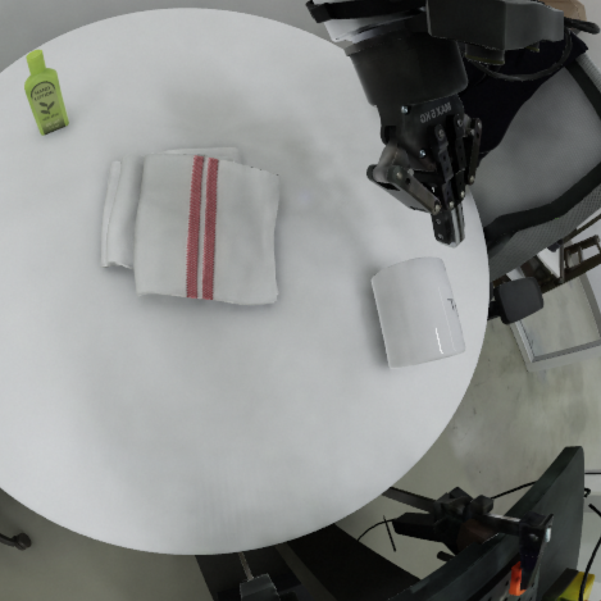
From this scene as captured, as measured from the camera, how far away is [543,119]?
301 mm

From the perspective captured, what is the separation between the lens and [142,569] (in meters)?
0.661

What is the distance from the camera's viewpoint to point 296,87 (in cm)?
42.5

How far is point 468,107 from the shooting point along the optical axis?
1.081ft

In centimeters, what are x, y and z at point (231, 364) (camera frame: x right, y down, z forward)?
(-6.1, 5.7, 27.1)

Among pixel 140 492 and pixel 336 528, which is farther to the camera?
pixel 336 528

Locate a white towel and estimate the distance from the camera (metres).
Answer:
(190,214), 0.251 metres

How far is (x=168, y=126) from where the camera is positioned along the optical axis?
32.2 centimetres

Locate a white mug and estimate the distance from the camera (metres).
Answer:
[427,310], 0.269 metres

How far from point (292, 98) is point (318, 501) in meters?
0.528

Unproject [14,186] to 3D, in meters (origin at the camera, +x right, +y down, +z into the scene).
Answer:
(-0.322, -0.129, 0.232)

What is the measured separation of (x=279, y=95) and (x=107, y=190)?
0.973 feet

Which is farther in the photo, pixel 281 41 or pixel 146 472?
pixel 281 41

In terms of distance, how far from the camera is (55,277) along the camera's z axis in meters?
0.231

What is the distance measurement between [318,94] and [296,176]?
20.5 cm

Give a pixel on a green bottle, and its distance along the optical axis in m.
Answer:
[44,108], 0.224 m

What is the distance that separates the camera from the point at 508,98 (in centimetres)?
28.3

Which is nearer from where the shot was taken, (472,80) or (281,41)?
(472,80)

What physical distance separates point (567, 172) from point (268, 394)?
49.4 centimetres

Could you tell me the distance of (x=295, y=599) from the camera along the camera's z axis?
167mm
